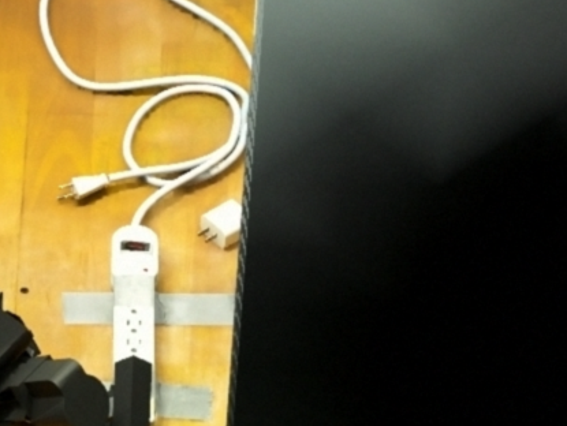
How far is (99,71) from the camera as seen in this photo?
3324mm

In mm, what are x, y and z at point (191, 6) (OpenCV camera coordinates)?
(-110, -248, 3396)

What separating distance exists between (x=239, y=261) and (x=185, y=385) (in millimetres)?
1170

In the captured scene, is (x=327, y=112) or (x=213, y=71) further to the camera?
(x=213, y=71)

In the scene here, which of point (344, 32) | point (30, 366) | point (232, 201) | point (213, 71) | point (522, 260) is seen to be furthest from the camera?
point (213, 71)

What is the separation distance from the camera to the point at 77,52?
334.6 centimetres

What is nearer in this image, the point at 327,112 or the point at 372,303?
the point at 327,112

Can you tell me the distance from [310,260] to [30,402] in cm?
86.8

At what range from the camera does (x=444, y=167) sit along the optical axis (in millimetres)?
1756

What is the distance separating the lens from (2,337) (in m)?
2.639

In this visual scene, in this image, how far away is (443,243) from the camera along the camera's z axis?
5.913 ft

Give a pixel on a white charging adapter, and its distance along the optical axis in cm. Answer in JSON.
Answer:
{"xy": [215, 223], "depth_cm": 310.8}

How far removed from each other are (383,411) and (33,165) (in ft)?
4.425

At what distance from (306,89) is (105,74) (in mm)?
1631

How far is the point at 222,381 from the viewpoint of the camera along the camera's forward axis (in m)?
2.976

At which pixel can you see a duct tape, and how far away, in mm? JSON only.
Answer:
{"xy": [181, 303], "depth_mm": 3053}

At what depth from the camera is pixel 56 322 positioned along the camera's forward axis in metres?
3.023

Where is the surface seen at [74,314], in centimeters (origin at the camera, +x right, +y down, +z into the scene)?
(-22.4, 10.9, 303.1)

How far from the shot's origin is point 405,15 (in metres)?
1.671
